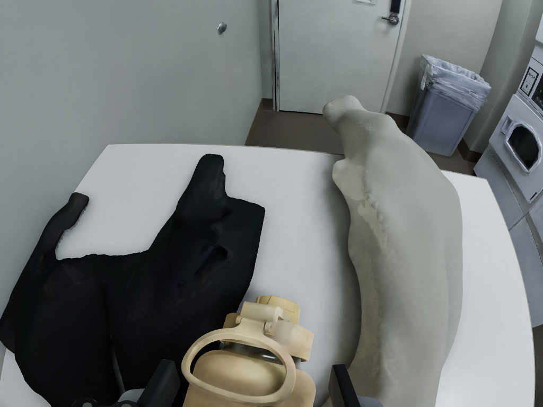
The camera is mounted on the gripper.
As seen in the photo, which lies farther from the camera: the bin located at 450,100 or the grey garment located at 412,356?
Probably the bin.

As seen in the photo, which lies farther from the camera: point 368,265 or point 285,326?
Probably point 368,265.

As seen in the photo, which lies farther from the camera: point 242,125 or point 389,382?
Probably point 242,125.

